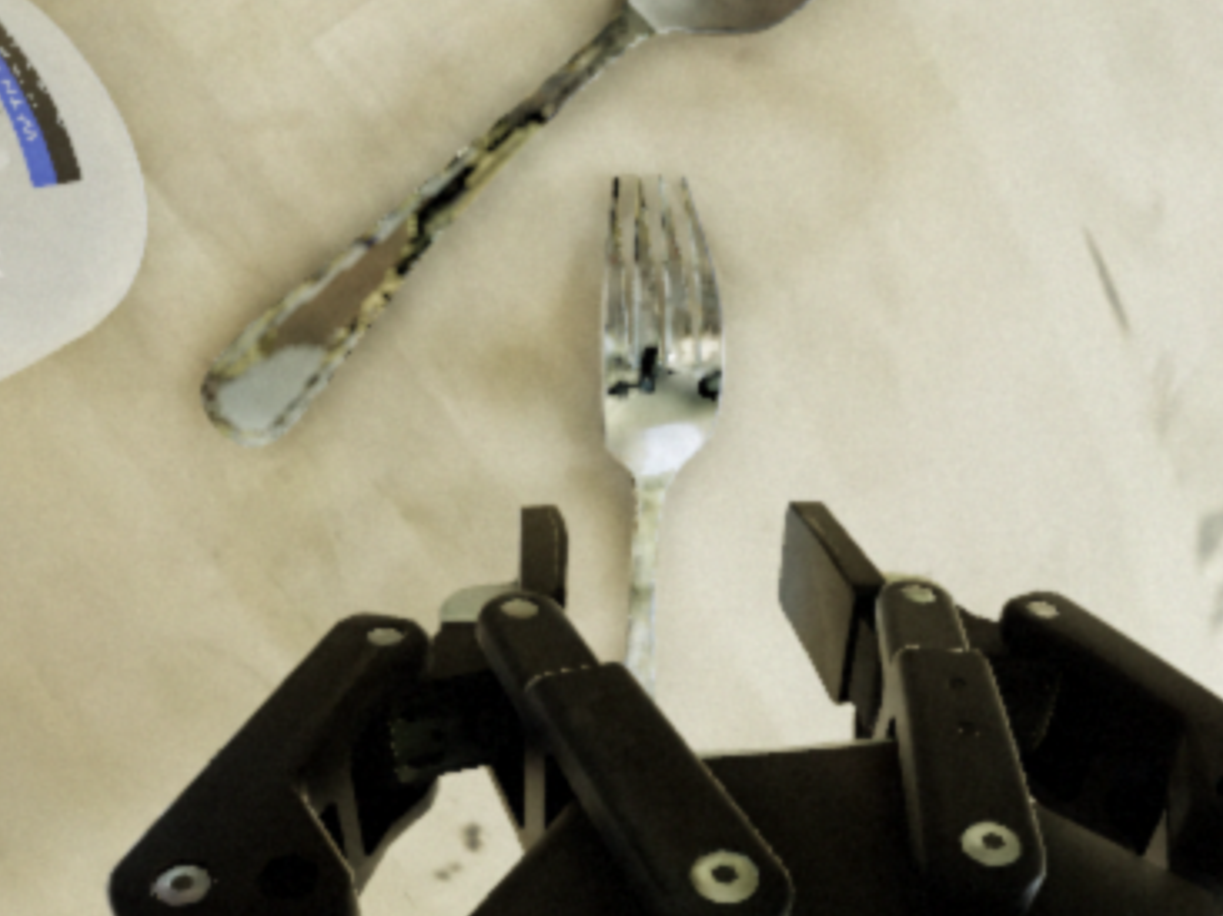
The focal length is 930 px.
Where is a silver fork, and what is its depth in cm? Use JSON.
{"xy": [649, 399], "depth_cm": 19.3}
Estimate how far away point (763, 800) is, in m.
0.090
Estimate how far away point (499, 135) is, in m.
0.179
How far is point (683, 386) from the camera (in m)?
0.192
